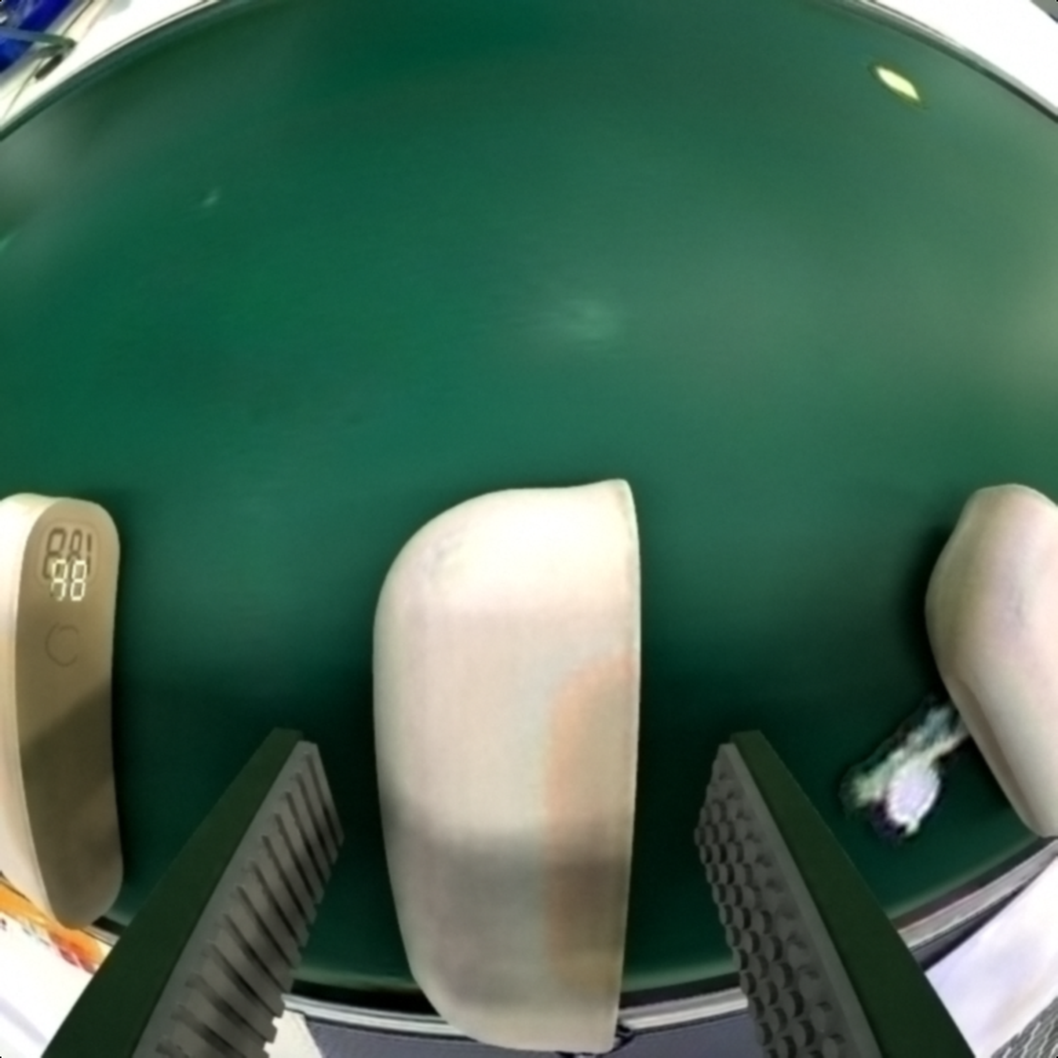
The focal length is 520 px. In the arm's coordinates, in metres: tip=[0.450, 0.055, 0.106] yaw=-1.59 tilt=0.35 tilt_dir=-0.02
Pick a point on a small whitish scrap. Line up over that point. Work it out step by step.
Small whitish scrap: at (922, 750)
Where the gripper would land: (518, 749)
Gap right in the image ~ 0.099 m
Gap up in the image ~ -0.012 m
Image right, in the arm's axes = (cos(yaw), sin(yaw)) = (cos(-1.59), sin(-1.59)) = (-0.019, -1.000)
Image up, in the arm's axes = (-sin(yaw), cos(yaw)) = (1.000, -0.019)
Move = gap right * image right + gap up * image up = 0.099 * (-0.019, -1.000) + (-0.012) * (1.000, -0.019) = (-0.014, -0.099) m
New position = tip + move = (0.450, 0.055) + (-0.014, -0.099) = (0.436, -0.044) m
Length of the move = sqrt((-0.014)**2 + (-0.099)**2) = 0.100 m
Lined up before moving (within 0.02 m)? 0.100 >= 0.02, so no
